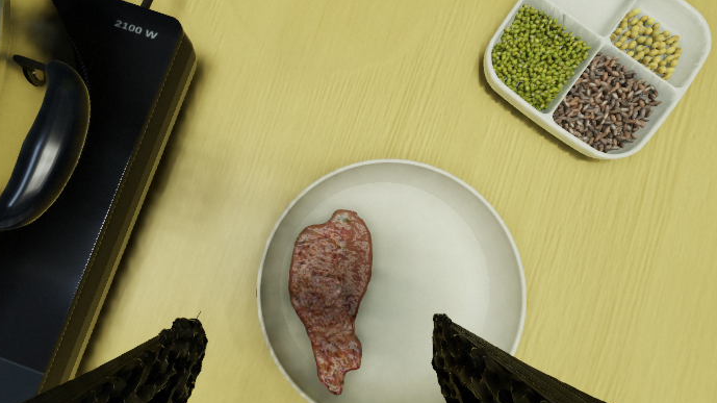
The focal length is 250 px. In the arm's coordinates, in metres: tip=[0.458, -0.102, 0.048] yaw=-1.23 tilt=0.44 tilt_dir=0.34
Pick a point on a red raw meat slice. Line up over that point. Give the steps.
Red raw meat slice: at (328, 322)
Where the gripper would land: (321, 280)
Gap right in the picture: about 0.006 m
Gap up in the picture: about -0.035 m
Picture right, in the arm's axes = (cos(yaw), sin(yaw)) = (cos(-1.23), sin(-1.23)) = (0.334, -0.942)
Picture up, in the arm's axes = (-sin(yaw), cos(yaw)) = (0.942, 0.334)
Move = gap right * picture right + gap up * picture up = 0.006 * (0.334, -0.942) + (-0.035) * (0.942, 0.334) = (-0.031, -0.017) m
New position = tip + move = (0.458, -0.102) + (-0.031, -0.017) = (0.427, -0.119) m
Distance to move = sqrt((-0.031)^2 + (-0.017)^2) = 0.035 m
Already lined up (within 0.02 m)? 0.035 >= 0.02, so no
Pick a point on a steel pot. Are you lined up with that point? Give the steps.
Steel pot: at (32, 135)
Where the gripper would land: (321, 280)
Gap right in the picture: about -0.119 m
Gap up in the picture: about 0.078 m
Picture right, in the arm's axes = (cos(yaw), sin(yaw)) = (cos(-1.23), sin(-1.23)) = (0.334, -0.942)
Picture up, in the arm's axes = (-sin(yaw), cos(yaw)) = (0.942, 0.334)
Move = gap right * picture right + gap up * picture up = -0.119 * (0.334, -0.942) + 0.078 * (0.942, 0.334) = (0.034, 0.138) m
New position = tip + move = (0.458, -0.102) + (0.034, 0.138) = (0.492, 0.036) m
Distance to move = sqrt(0.034^2 + 0.138^2) = 0.142 m
Lined up (within 0.02 m)? 0.142 >= 0.02, so no
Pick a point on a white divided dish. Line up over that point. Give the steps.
White divided dish: at (630, 60)
Where the gripper would land: (321, 280)
Gap right in the picture: about 0.274 m
Gap up in the picture: about 0.189 m
Picture right, in the arm's axes = (cos(yaw), sin(yaw)) = (cos(-1.23), sin(-1.23)) = (0.334, -0.942)
Picture up, in the arm's axes = (-sin(yaw), cos(yaw)) = (0.942, 0.334)
Move = gap right * picture right + gap up * picture up = 0.274 * (0.334, -0.942) + 0.189 * (0.942, 0.334) = (0.270, -0.195) m
New position = tip + move = (0.458, -0.102) + (0.270, -0.195) = (0.728, -0.297) m
Distance to move = sqrt(0.270^2 + (-0.195)^2) = 0.333 m
Already lined up (within 0.02 m)? 0.333 >= 0.02, so no
